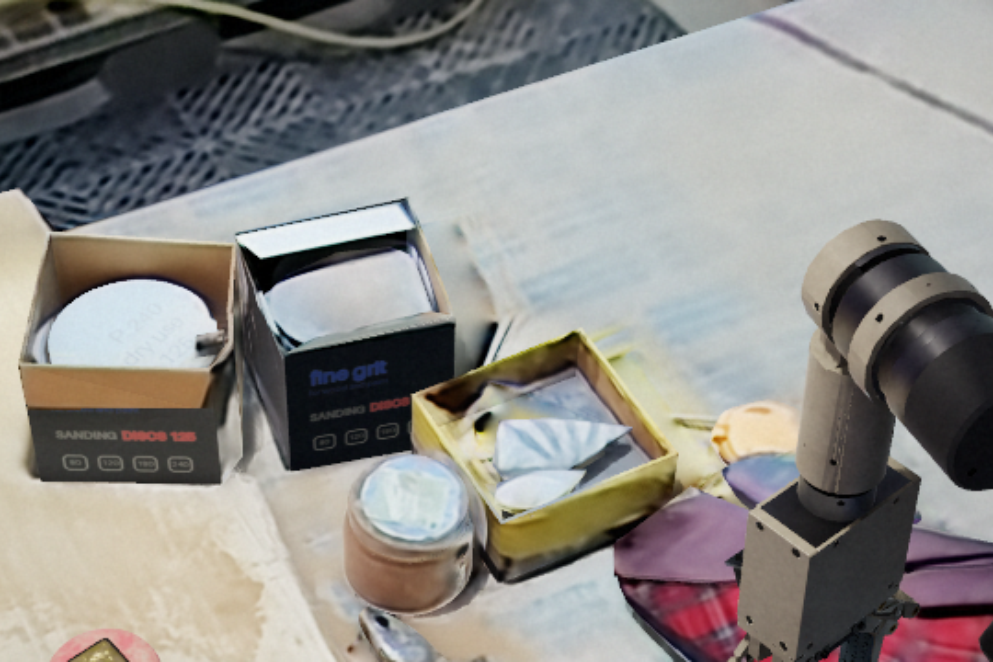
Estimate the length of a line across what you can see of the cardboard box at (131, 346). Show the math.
Actual span ≈ 17.2 cm
Edges: (128, 483), (134, 237)
Span in pixels = √((134 − 128)² + (483 − 237)²) = 246 px
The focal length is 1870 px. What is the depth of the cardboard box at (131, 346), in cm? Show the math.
Depth = focal length × actual span / span in pixels = 1870 × 17.2 / 246 = 130.7 cm
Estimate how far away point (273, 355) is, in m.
1.279
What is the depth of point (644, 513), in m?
1.282
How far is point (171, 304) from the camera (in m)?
1.312
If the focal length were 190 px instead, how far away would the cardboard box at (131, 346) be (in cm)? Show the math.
Depth = focal length × actual span / span in pixels = 190 × 17.2 / 246 = 13.3 cm
